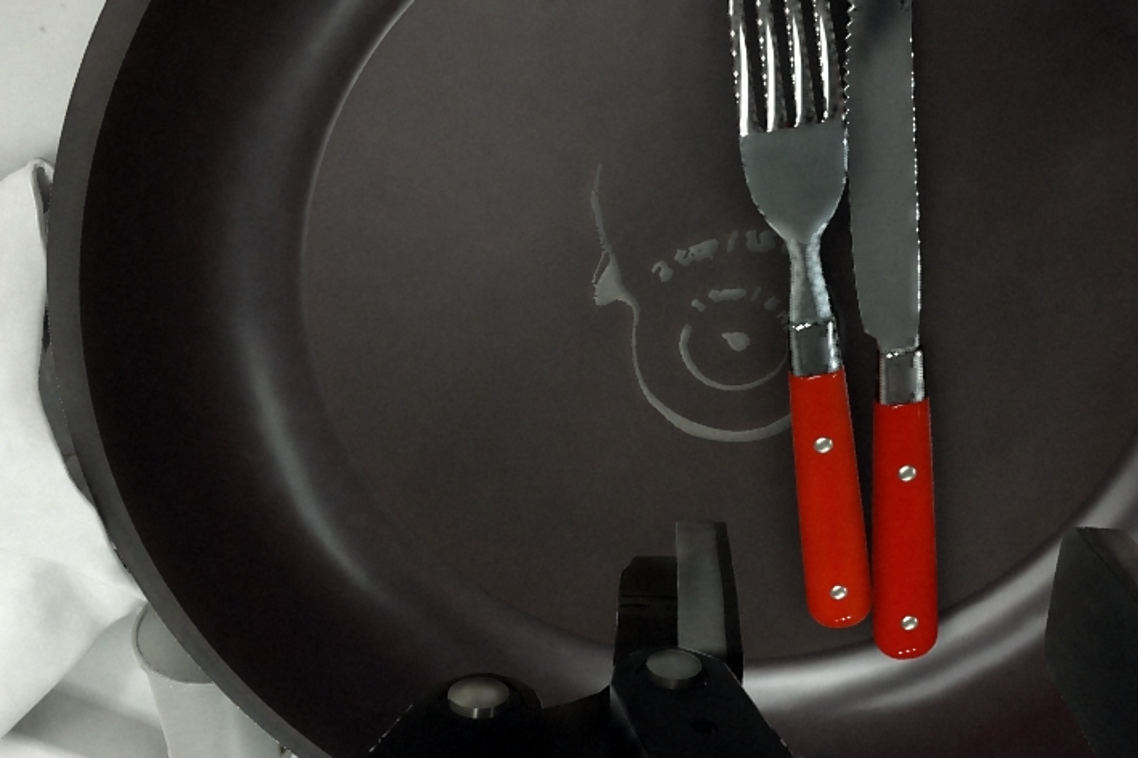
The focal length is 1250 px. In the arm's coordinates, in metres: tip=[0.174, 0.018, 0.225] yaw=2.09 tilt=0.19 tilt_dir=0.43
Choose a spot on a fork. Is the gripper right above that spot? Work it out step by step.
Fork: pixel (803, 174)
Spot straight below the gripper: (793, 206)
Error right in the picture ~ 0.001 m
Error up in the picture ~ 0.008 m
Picture right, in the arm's axes = (cos(yaw), sin(yaw)) = (cos(2.09), sin(2.09)) = (-0.496, 0.868)
Picture up, in the arm's axes = (-sin(yaw), cos(yaw)) = (-0.868, -0.496)
Move = error right * picture right + error up * picture up = 0.001 * (-0.496, 0.868) + 0.008 * (-0.868, -0.496) = (-0.007, -0.003) m
Target = tip + move = (0.174, 0.018) + (-0.007, -0.003) = (0.167, 0.015) m
Distance to move = sqrt((-0.007)**2 + (-0.003)**2) = 0.008 m
Lined up (within 0.02 m)? 0.008 < 0.02, so yes
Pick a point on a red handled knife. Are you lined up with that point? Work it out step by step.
Red handled knife: pixel (881, 215)
Spot straight below the gripper: (793, 206)
Error right in the picture ~ 0.022 m
Error up in the picture ~ -0.006 m
Picture right, in the arm's axes = (cos(yaw), sin(yaw)) = (cos(2.09), sin(2.09)) = (-0.496, 0.868)
Picture up, in the arm's axes = (-sin(yaw), cos(yaw)) = (-0.868, -0.496)
Move = error right * picture right + error up * picture up = 0.022 * (-0.496, 0.868) + (-0.006) * (-0.868, -0.496) = (-0.006, 0.022) m
Target = tip + move = (0.174, 0.018) + (-0.006, 0.022) = (0.168, 0.040) m
Distance to move = sqrt((-0.006)**2 + 0.022**2) = 0.023 m
Lined up (within 0.02 m)? 0.023 >= 0.02, so no
